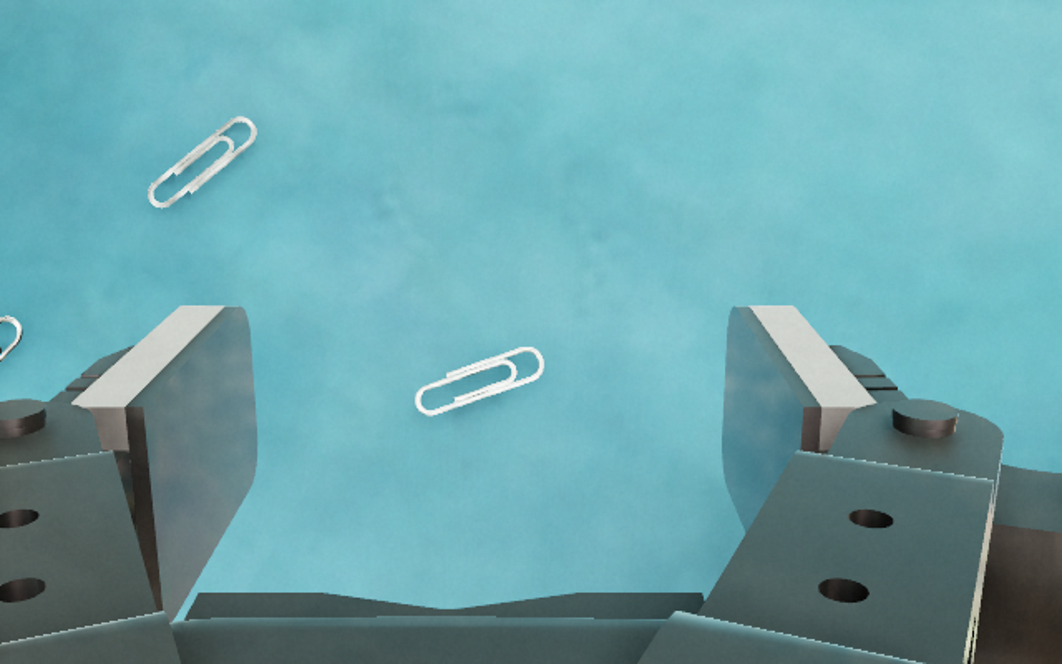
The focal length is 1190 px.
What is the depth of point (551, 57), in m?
0.260
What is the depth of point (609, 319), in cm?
24.9
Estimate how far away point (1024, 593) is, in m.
0.090
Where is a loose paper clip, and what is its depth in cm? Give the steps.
Position in the image: (194, 185)
Edges: (152, 204), (252, 122)
Size in the image = √((252 - 152)² + (204 - 122)²) = 129 px
Actual size ≈ 2.8 cm
Distance from the camera = focal length · actual size / size in the image = 1190 · 2.8 / 129 = 25.8 cm
